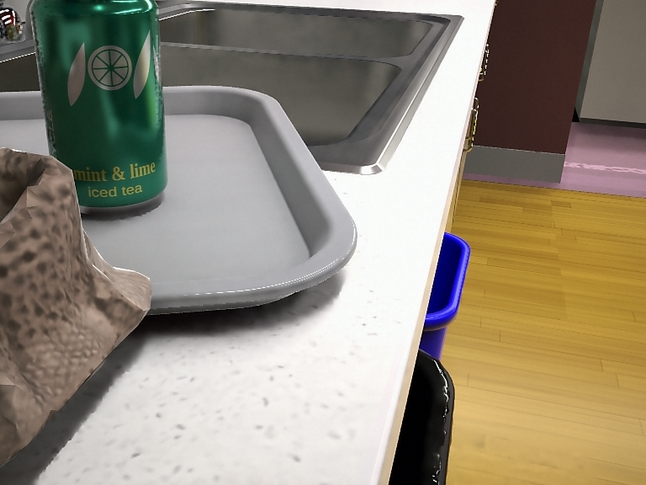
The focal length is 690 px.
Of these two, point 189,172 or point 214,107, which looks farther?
point 214,107

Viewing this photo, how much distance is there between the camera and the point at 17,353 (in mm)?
177

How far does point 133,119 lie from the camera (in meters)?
0.315

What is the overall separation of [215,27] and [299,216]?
3.174ft

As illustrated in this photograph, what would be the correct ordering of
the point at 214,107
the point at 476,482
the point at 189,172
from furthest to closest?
1. the point at 476,482
2. the point at 214,107
3. the point at 189,172

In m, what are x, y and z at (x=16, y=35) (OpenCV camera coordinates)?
(-0.358, -0.241, 0.787)

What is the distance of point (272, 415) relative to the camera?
0.217m

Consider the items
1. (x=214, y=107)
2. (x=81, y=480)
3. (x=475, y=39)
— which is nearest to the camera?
(x=81, y=480)

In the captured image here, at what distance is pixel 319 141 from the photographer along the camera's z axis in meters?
0.843

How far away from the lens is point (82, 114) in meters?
0.306

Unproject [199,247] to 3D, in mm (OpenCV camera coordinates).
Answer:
(-55, 2, 308)

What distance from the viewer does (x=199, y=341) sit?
0.252 metres

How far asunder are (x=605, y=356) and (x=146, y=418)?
181.1 centimetres

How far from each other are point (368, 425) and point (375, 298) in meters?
0.080

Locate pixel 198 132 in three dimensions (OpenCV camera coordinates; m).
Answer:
(-0.084, -0.075, 0.465)

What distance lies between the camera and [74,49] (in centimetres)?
29.4

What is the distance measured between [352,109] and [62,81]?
55.0 cm

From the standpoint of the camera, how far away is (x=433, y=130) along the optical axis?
52.6cm

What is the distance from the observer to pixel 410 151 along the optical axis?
476 mm

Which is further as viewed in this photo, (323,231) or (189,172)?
(189,172)

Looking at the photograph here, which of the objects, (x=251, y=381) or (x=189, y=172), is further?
(x=189, y=172)

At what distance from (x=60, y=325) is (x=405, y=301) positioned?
5.68 inches

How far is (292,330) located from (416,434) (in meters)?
0.641
